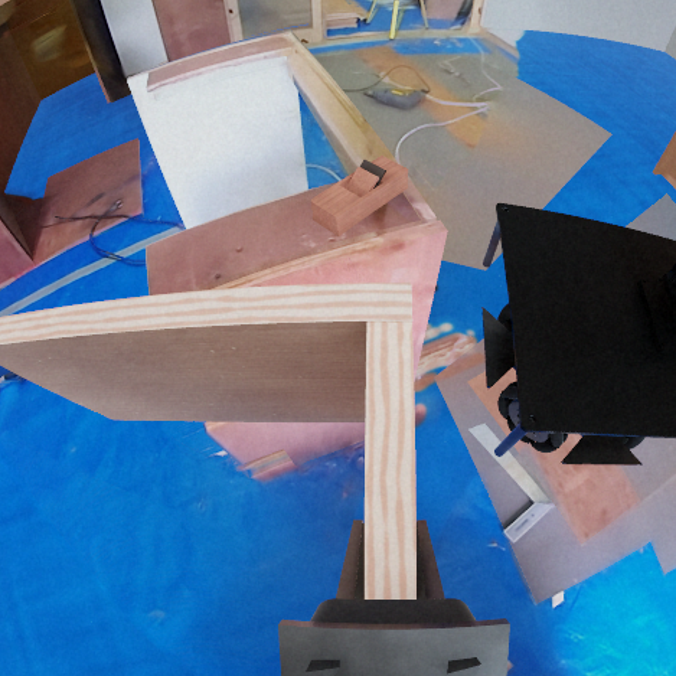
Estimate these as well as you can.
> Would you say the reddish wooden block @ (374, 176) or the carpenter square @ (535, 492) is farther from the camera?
carpenter square
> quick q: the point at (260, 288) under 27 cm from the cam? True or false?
true
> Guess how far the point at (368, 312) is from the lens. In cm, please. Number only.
14.1
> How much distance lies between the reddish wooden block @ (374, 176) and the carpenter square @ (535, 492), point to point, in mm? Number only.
771
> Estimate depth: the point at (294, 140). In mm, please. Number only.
1059
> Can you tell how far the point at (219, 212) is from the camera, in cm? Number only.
116.2
